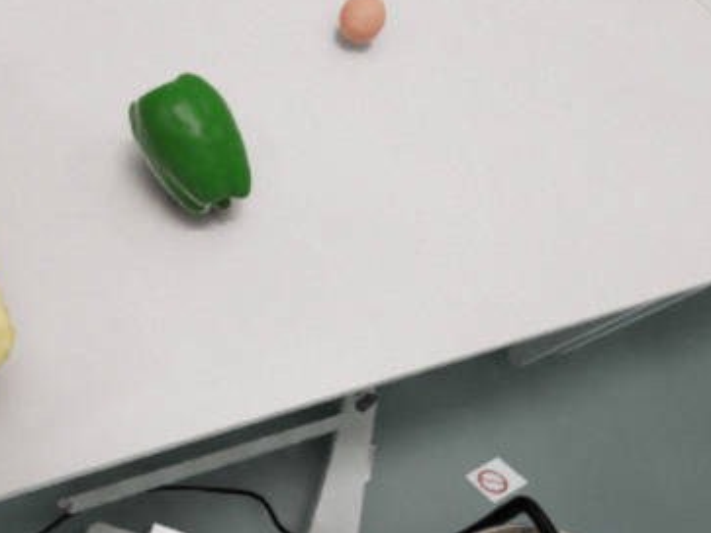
Q: Which object has the greater depth, the green pepper at (175,116) or the pinkish-orange egg at (367,12)?
A: pinkish-orange egg
Q: Is it the spot at pixel (416,416) or the spot at pixel (328,349) that's closer to the camera?
A: spot at pixel (328,349)
Q: The spot at pixel (443,345) from the pinkish-orange egg at (367,12), distance (metres)? No need to be exact.
A: 0.36
Q: How far does the camera sit from the spot at pixel (443,345) (metres)? No need to be exact.
A: 0.48
